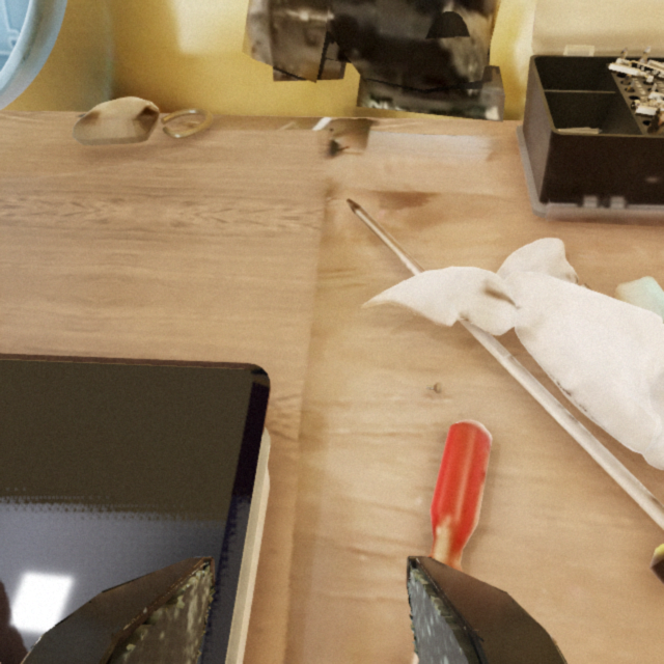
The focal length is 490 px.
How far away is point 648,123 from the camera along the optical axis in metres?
0.233

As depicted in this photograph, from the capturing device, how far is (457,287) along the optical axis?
19.6 centimetres

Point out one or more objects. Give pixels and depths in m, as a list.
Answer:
- thin open ring (196, 129): 0.319 m
- red screwdriver (450, 504): 0.153 m
- white crumpled tissue (573, 351): 0.173 m

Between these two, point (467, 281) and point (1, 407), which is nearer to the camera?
point (1, 407)

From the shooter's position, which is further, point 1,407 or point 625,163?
point 625,163

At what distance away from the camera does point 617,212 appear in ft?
0.797

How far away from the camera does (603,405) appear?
0.539 ft

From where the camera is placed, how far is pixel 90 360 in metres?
0.167

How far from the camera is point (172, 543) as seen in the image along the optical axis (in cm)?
13.0

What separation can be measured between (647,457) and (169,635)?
0.158 m

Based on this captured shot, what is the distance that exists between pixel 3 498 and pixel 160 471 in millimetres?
44

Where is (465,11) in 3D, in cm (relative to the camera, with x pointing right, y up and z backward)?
(6.4, 15.4, -23.6)

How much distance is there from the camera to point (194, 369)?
0.528 feet

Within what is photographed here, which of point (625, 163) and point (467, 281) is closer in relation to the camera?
point (467, 281)

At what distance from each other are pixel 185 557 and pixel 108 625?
0.088 m

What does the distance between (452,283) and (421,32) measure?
0.455 feet

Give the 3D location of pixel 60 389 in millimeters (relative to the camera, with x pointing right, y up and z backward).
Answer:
(-88, -19, -159)

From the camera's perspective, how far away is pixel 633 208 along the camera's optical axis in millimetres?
242
